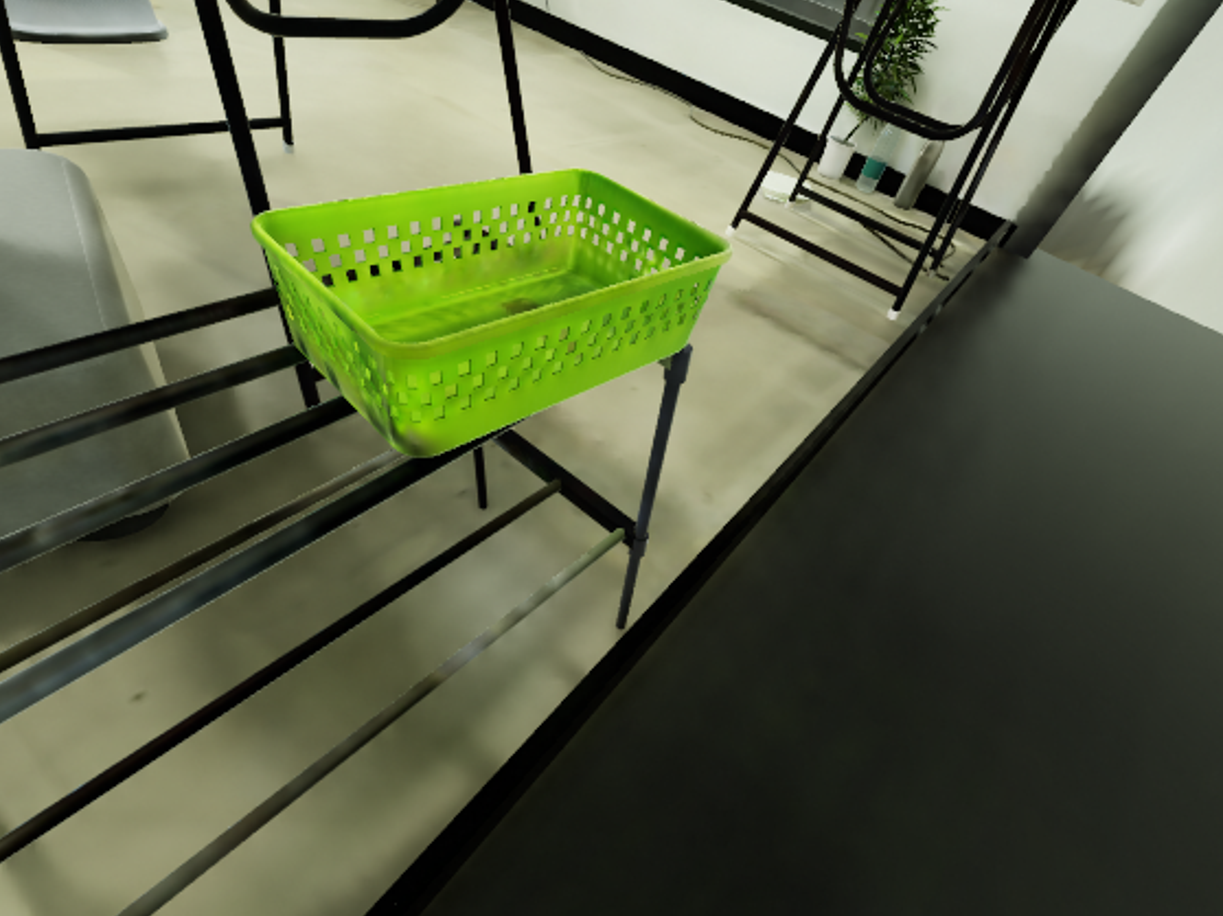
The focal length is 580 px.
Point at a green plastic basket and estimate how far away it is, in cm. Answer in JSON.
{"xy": [395, 367], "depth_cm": 27.7}
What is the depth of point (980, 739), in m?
0.77
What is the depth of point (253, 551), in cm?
27.4
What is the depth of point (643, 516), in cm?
59.7
